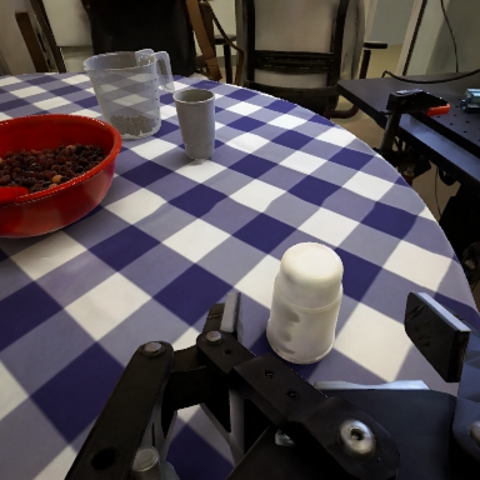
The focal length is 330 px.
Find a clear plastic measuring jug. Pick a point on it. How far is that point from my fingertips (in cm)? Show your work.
Where the fingertips would meet: at (320, 300), depth ≈ 16.7 cm
Clear plastic measuring jug: at (131, 105), depth ≈ 39.8 cm
Forward = object depth - fingertip depth = 39.8 - 16.7 = 23.1 cm
Right of the fingertips ≈ -18.3 cm
Down from the fingertips ≈ -19.0 cm
Total distance = √(forward² + right² + down²) = √(23.1² + (-18.3)² + (-19.0)²) = 35.1 cm
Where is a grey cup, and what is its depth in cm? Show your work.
Position in the image: (203, 114)
Opposite edges: (193, 88), (195, 158)
Size in the image = √((195 - 193)² + (158 - 88)²) = 70 px
True size ≈ 7.6 cm
Depth = focal length · true size / size in the image = 330 · 7.6 / 70 = 35.8 cm
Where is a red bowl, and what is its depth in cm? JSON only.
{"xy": [63, 211], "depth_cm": 26.7}
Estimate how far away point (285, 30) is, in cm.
122.5
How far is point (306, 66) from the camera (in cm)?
122.4
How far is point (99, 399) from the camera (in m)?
0.19
